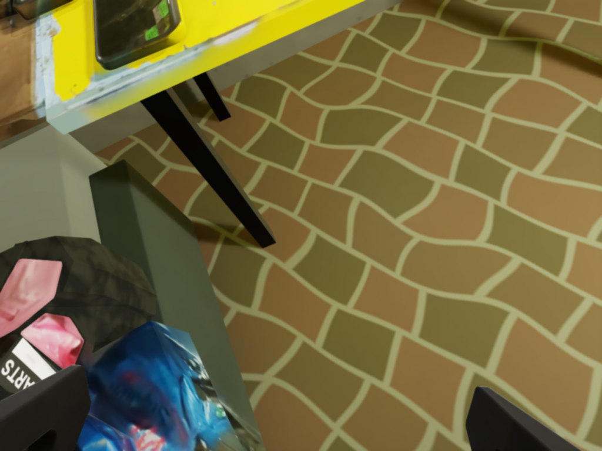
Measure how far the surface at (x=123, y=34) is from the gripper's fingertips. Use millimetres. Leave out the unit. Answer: 390
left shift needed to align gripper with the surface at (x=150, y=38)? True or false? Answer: True.
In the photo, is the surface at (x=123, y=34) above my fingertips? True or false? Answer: True.
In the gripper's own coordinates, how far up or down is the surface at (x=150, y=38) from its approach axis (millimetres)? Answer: up: 94
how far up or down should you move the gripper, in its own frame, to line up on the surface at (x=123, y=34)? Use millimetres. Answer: up: 97
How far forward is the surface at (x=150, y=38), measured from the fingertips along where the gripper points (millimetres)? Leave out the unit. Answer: 328
